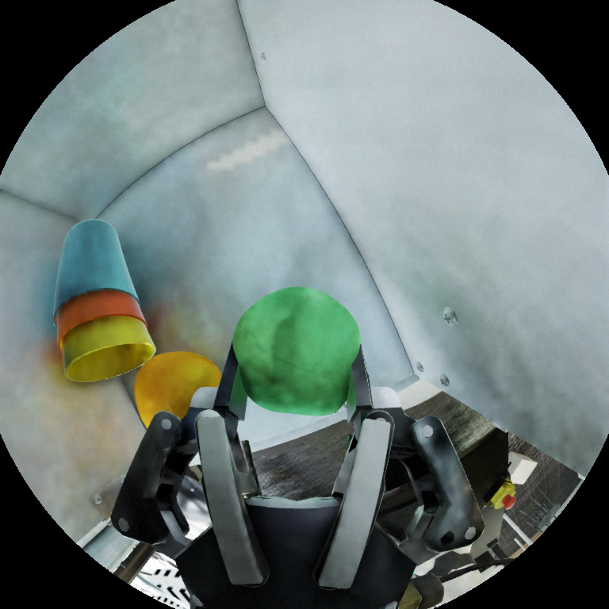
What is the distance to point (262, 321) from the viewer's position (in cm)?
8.8

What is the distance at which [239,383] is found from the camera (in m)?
0.094

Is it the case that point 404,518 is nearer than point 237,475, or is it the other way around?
point 237,475

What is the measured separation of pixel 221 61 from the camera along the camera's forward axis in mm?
95

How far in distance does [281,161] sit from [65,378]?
0.805 ft

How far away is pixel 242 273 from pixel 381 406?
12.3cm

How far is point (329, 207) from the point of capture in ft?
0.508

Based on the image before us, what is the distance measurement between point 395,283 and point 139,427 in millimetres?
240

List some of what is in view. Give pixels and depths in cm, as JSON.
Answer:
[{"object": "orange cup", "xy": [86, 307], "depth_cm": 9.4}, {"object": "blue cup", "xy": [86, 254], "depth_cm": 10.6}, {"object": "green toy", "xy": [306, 329], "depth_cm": 8.4}, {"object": "yellow cup", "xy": [90, 341], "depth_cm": 8.9}]

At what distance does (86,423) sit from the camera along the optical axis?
99mm

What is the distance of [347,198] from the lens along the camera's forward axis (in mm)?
121

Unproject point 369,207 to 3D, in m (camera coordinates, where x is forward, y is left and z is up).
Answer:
(0.099, -0.031, 0.047)

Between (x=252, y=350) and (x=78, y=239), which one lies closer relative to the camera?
(x=252, y=350)

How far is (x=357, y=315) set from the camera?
0.494 feet

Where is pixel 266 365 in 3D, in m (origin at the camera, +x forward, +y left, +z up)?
(0.081, 0.014, -0.023)

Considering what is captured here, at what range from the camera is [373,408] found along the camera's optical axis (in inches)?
3.16

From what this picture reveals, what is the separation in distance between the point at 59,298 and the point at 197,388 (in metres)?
0.116

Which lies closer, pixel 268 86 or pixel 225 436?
pixel 225 436
